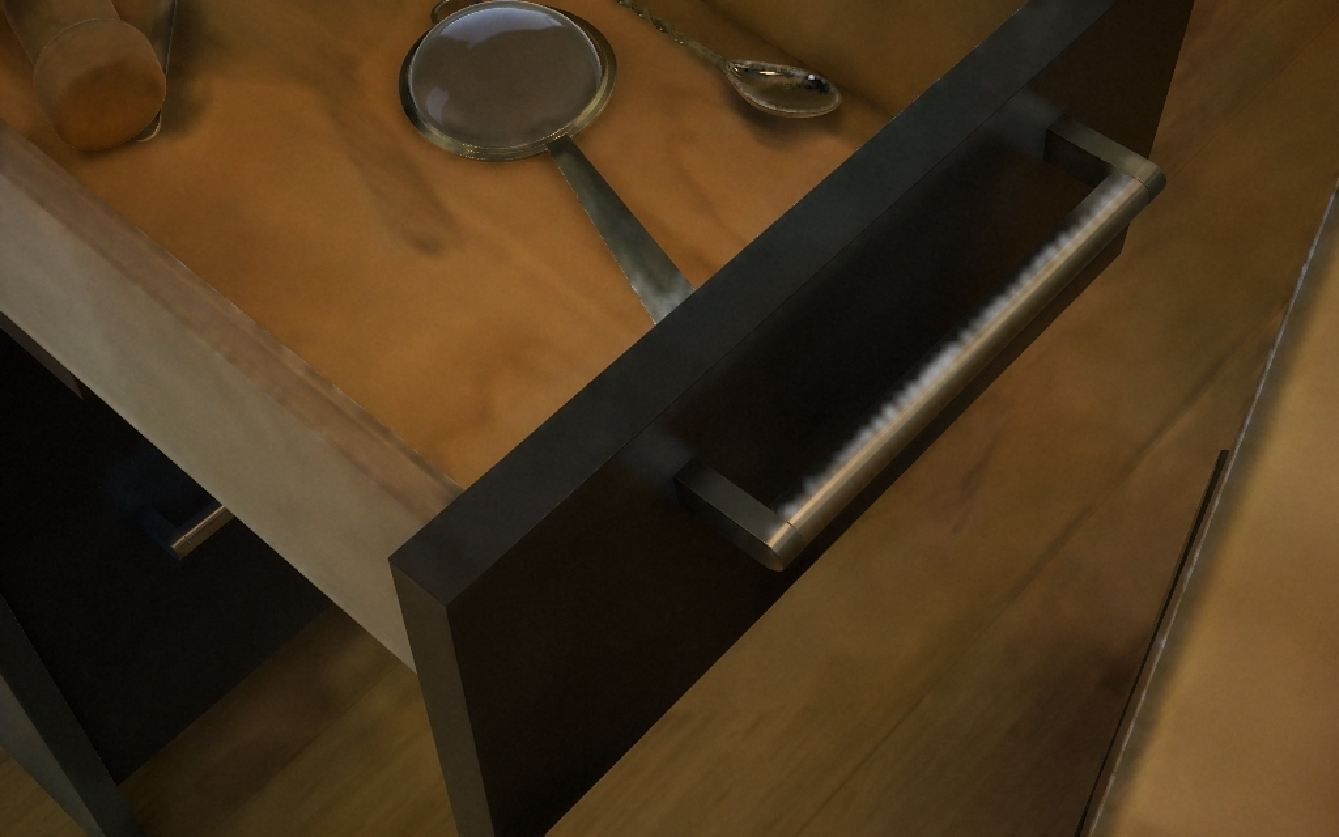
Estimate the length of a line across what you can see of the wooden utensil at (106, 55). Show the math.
Physical size: about 4.1 cm
Opposite edges: (32, 82), (149, 40)
Size in pixels = sqrt((149 - 32)^2 + (82 - 40)^2) = 124 px
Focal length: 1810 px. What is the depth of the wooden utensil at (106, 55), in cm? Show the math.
Distance = focal length * physical size / size in pixels = 1810 * 4.1 / 124 = 59.8 cm
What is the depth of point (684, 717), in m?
1.169
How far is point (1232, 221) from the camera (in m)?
1.419
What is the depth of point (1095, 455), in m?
1.288
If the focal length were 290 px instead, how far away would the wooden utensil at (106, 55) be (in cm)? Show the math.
Distance = focal length * physical size / size in pixels = 290 * 4.1 / 124 = 9.6 cm
